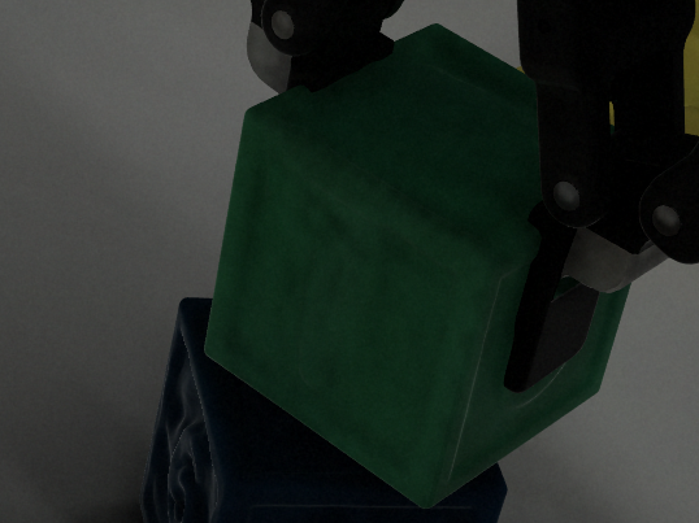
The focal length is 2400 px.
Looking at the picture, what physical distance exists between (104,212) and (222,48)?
87 mm

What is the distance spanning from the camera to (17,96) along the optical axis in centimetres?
60.9

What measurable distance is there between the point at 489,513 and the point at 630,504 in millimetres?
93

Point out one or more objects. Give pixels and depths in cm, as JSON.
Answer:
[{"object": "green block", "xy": [331, 319], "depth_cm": 41.1}]

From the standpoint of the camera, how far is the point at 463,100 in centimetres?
42.0

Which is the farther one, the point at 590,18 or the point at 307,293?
the point at 307,293

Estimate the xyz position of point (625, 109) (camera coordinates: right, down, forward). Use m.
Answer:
(0.046, -0.025, 0.397)

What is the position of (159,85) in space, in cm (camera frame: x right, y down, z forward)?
(-5.0, -4.6, 62.7)

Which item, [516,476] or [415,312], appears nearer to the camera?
[415,312]

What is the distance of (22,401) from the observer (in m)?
0.518

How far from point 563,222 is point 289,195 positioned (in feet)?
0.163

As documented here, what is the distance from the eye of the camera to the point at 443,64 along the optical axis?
1.424ft

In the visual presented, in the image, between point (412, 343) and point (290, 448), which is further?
point (290, 448)

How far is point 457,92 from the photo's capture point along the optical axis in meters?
0.421

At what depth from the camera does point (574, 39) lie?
0.365 metres

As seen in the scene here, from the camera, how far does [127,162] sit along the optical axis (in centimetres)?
59.6

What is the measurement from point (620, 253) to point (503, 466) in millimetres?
154

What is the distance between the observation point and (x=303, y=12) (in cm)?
40.6
